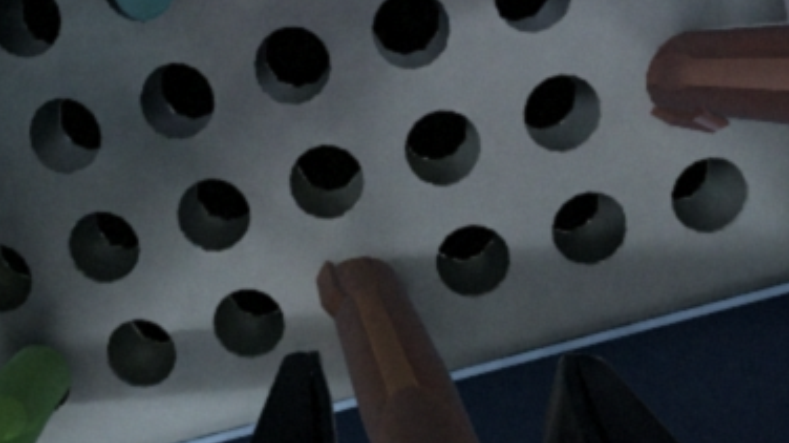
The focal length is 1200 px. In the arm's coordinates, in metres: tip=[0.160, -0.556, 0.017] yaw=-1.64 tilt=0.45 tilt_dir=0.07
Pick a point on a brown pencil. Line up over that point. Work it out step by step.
Brown pencil: at (414, 391)
Going straight down, the gripper lands at: (411, 230)
Offset right in the image ≈ -0.001 m
Offset up in the image ≈ -0.002 m
Image right, in the arm's axes = (cos(yaw), sin(yaw)) = (cos(-1.64), sin(-1.64)) = (-0.069, -0.998)
Image up, in the arm's axes = (-sin(yaw), cos(yaw)) = (0.998, -0.069)
Move = offset right × image right + offset up × image up = -0.001 × (-0.069, -0.998) + (-0.002) × (0.998, -0.069) = (-0.002, 0.001) m
New position = tip + move = (0.160, -0.556) + (-0.002, 0.001) = (0.158, -0.555) m
Distance to move = √((-0.002)² + 0.001²) = 0.002 m
Already lined up (within 0.02 m)? 0.002 < 0.02, so yes
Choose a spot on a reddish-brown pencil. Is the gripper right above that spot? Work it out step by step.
Reddish-brown pencil: at (764, 85)
Going straight down, the gripper lands at: (411, 230)
Offset right in the image ≈ 0.037 m
Offset up in the image ≈ 0.027 m
Image right, in the arm's axes = (cos(yaw), sin(yaw)) = (cos(-1.64), sin(-1.64)) = (-0.069, -0.998)
Image up, in the arm's axes = (-sin(yaw), cos(yaw)) = (0.998, -0.069)
Move = offset right × image right + offset up × image up = 0.037 × (-0.069, -0.998) + 0.027 × (0.998, -0.069) = (0.024, -0.039) m
New position = tip + move = (0.160, -0.556) + (0.024, -0.039) = (0.184, -0.595) m
Distance to move = √(0.024² + (-0.039)²) = 0.046 m
Lined up (within 0.02 m)? 0.046 ≥ 0.02, so no
